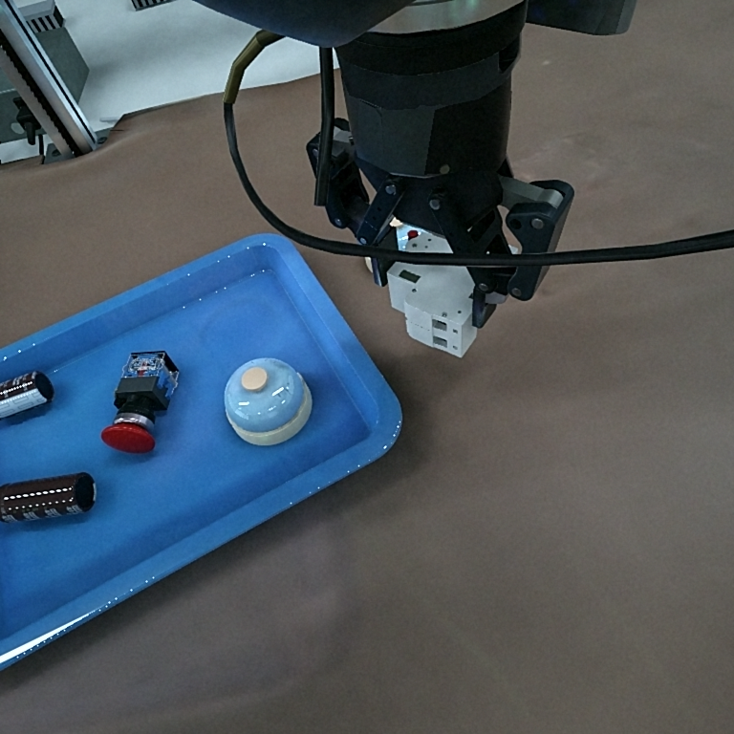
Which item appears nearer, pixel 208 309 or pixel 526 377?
pixel 526 377

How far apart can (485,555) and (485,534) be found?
0.014m

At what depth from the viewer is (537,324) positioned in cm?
43.5

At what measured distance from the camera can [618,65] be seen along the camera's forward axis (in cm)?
62.6

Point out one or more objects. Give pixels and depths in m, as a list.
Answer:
- red push button [158, 385]: 0.415 m
- short electrolytic capacitor [34, 396]: 0.434 m
- brown electrolytic capacitor [26, 500]: 0.373 m
- blue bell [271, 407]: 0.379 m

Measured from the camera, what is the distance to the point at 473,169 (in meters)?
0.231

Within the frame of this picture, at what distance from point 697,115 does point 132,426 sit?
634 millimetres

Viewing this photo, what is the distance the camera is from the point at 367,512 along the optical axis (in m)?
0.367

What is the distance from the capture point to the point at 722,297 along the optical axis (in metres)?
0.425

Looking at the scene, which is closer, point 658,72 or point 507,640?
point 507,640

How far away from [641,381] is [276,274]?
1.076 ft

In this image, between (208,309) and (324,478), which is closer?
(324,478)

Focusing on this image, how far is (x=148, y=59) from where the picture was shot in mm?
828

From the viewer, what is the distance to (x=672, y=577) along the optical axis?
0.318 m

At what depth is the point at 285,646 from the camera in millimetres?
327

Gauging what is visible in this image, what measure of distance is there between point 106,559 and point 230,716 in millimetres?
139

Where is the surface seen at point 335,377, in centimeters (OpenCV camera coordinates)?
(-2.5, 0.8, 42.8)

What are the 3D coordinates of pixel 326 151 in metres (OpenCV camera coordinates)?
(-0.017, -0.090, 0.218)
